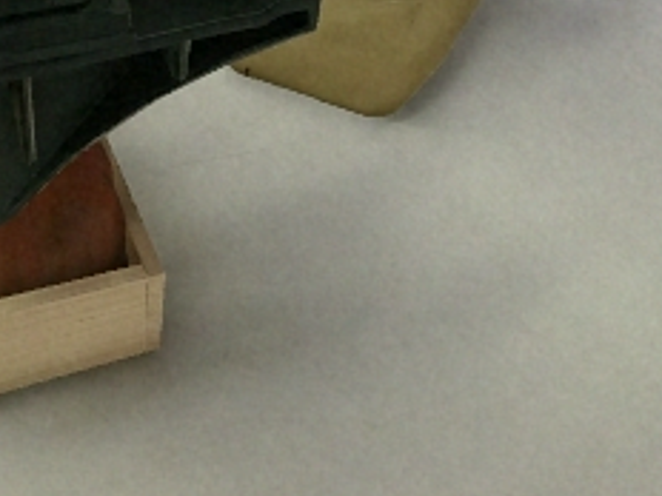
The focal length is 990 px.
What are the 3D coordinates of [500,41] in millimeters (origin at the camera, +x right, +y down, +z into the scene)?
(90, -110, 527)

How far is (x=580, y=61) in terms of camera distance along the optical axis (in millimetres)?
530

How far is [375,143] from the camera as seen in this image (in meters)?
0.462

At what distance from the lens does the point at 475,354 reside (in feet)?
1.307

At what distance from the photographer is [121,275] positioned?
1.080 feet

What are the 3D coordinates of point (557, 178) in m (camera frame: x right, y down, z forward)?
(0.109, -0.033, 0.471)

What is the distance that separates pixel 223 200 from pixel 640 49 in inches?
10.45

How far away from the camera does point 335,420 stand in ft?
1.208

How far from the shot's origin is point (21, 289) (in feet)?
1.081

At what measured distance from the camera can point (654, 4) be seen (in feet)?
1.890

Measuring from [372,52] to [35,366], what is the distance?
21.6cm

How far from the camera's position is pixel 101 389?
14.12 inches

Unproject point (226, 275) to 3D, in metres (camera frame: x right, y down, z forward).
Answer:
(-0.042, 0.011, 0.400)

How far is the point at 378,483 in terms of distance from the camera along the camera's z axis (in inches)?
13.99
